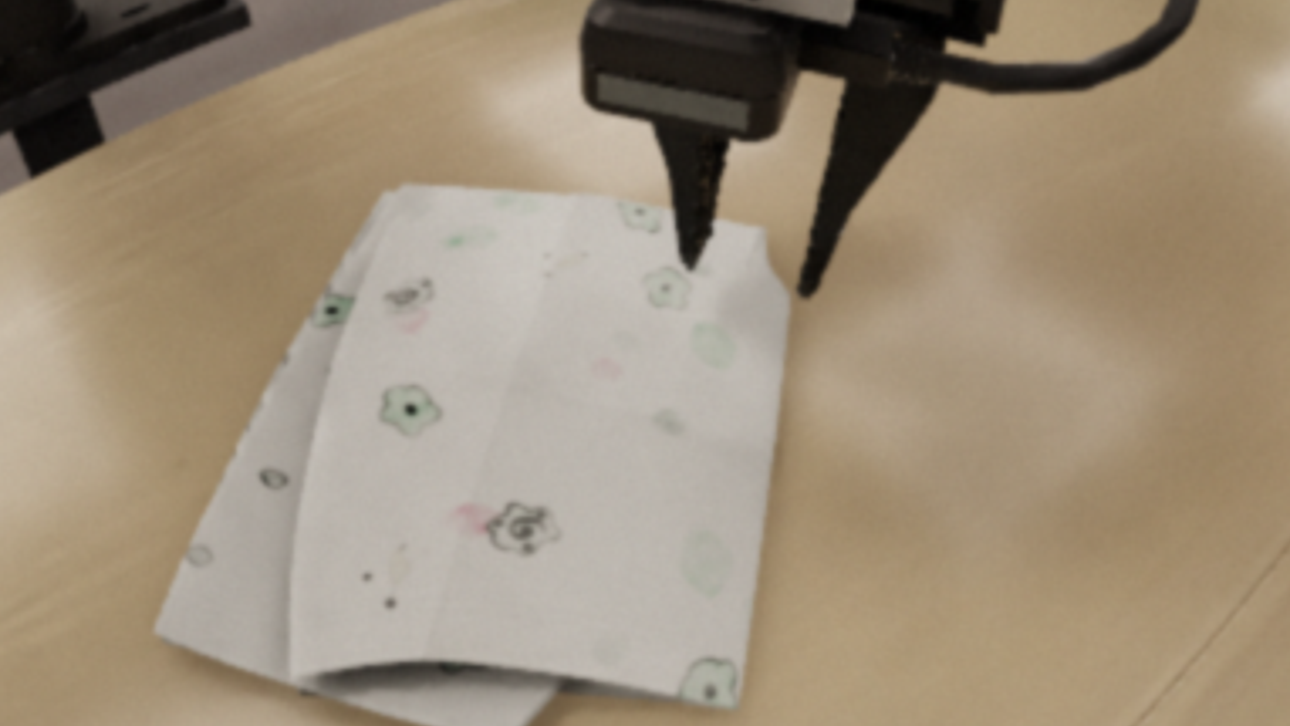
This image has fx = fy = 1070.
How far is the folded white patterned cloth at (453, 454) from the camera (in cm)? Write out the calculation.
Real size ≈ 14.7 cm
Edge pixels: (246, 425), (766, 499)
Size in the image = √((766 - 246)² + (499 - 425)²) = 525 px
Depth = focal length × real size / size in the image = 1070 × 14.7 / 525 = 30.0 cm
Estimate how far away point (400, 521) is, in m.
0.261
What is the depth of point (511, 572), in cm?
25.5
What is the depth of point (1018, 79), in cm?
19.3
